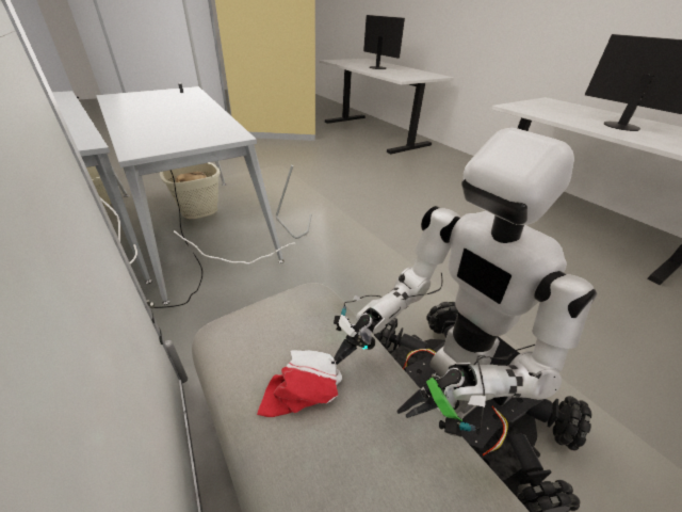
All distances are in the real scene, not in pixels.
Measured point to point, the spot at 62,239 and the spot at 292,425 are 26 in apart.
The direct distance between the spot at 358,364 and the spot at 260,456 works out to 14 in.
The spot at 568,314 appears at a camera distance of 26 in.
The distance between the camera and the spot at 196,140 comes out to 59 in.
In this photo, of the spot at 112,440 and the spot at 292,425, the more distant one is the spot at 292,425.
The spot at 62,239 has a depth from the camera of 22 in.
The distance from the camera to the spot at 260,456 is 32 in.
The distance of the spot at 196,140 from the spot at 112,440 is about 51 in.
